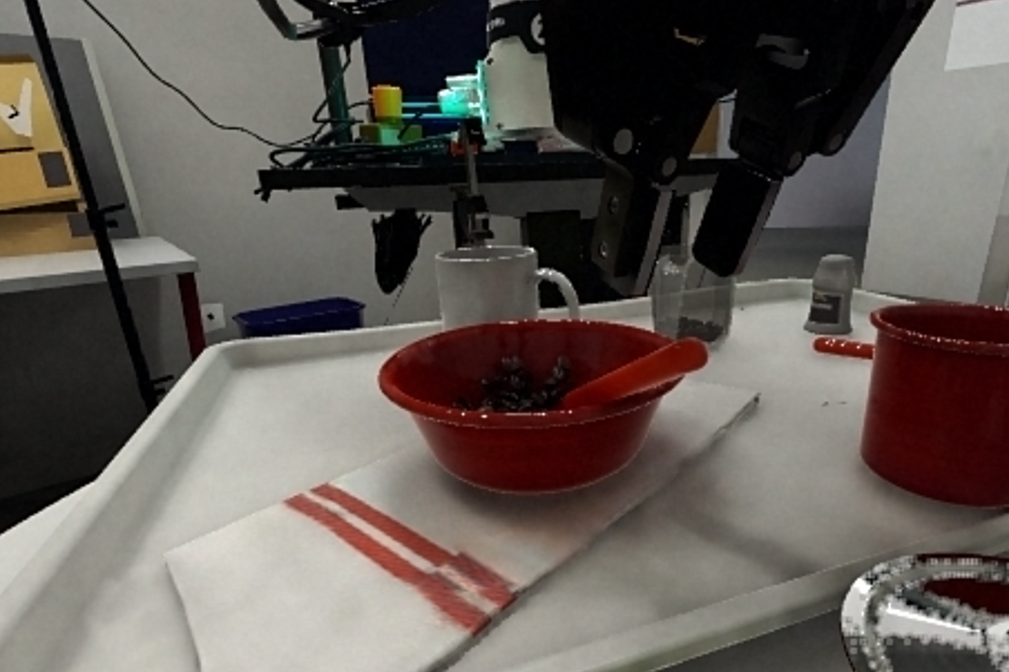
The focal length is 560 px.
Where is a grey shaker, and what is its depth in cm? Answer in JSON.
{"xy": [827, 309], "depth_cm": 53.5}
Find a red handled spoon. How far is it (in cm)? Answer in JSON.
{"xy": [686, 362], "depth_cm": 19.5}
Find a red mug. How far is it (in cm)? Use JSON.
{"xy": [934, 405], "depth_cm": 25.6}
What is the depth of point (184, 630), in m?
0.21
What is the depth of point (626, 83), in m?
0.13
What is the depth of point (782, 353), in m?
0.49
